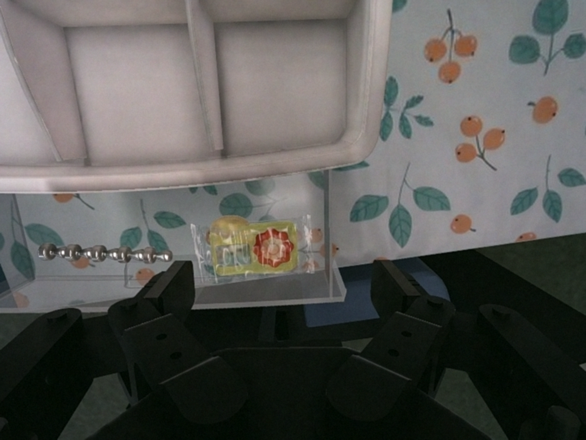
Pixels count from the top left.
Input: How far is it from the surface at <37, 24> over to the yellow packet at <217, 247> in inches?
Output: 4.8 inches.
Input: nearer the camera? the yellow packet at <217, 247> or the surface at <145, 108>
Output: The surface at <145, 108>.
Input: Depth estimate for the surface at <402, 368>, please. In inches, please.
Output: 2.7 inches.
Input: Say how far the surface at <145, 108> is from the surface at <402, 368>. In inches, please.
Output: 5.2 inches.
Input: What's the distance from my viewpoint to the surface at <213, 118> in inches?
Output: 4.7 inches.
